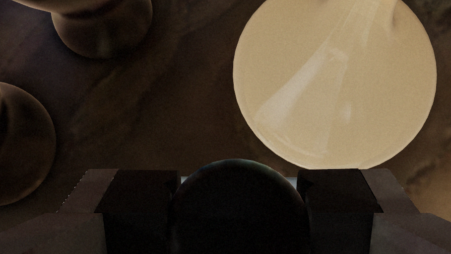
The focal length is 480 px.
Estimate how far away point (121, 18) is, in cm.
17.7
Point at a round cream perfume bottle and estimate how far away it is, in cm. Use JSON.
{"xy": [345, 80], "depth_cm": 14.6}
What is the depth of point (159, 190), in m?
0.069
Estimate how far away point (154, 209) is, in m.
0.064
